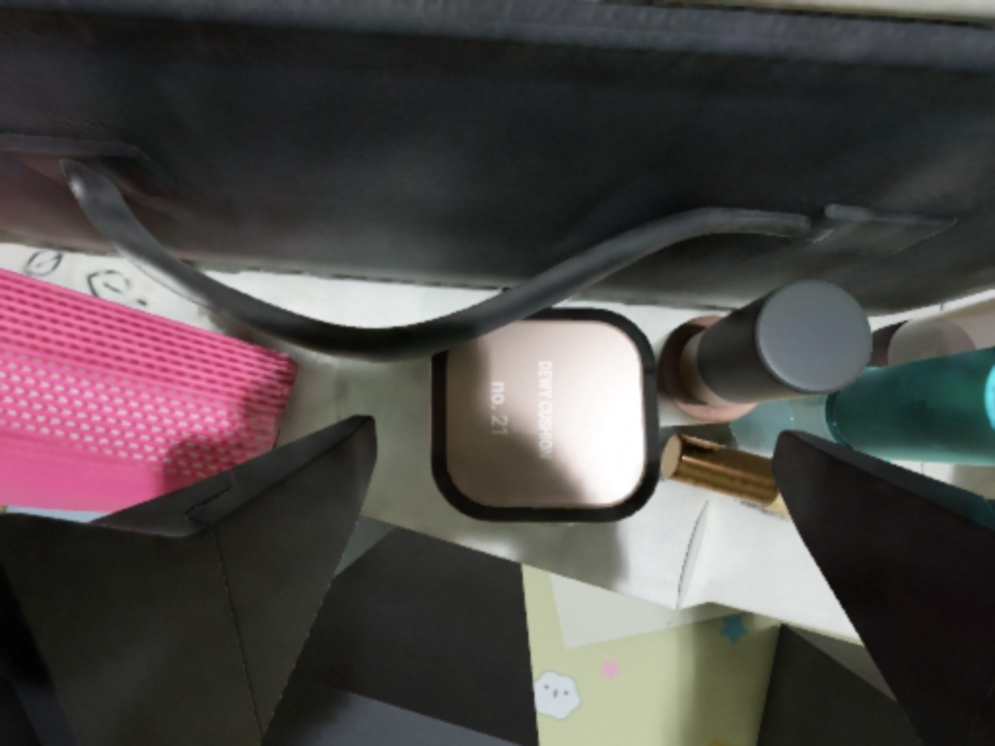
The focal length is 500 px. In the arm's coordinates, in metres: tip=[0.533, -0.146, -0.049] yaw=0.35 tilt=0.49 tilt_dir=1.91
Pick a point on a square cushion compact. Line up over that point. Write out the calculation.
Square cushion compact: pixel (562, 453)
Where the gripper would land: (561, 443)
Offset right in the picture: about 0.000 m
Offset up in the picture: about -0.002 m
Picture right, in the arm's axes = (cos(yaw), sin(yaw)) = (cos(0.35), sin(0.35)) = (0.939, 0.343)
Picture up, in the arm's axes = (-sin(yaw), cos(yaw)) = (-0.343, 0.939)
Move = offset right * picture right + offset up * picture up = 0.000 * (0.939, 0.343) + (-0.002) * (-0.343, 0.939) = (0.001, -0.002) m
New position = tip + move = (0.533, -0.146) + (0.001, -0.002) = (0.534, -0.148) m
Distance to move = sqrt(0.001^2 + (-0.002)^2) = 0.002 m
Lined up before moving (within 0.02 m)? 0.002 < 0.02, so yes
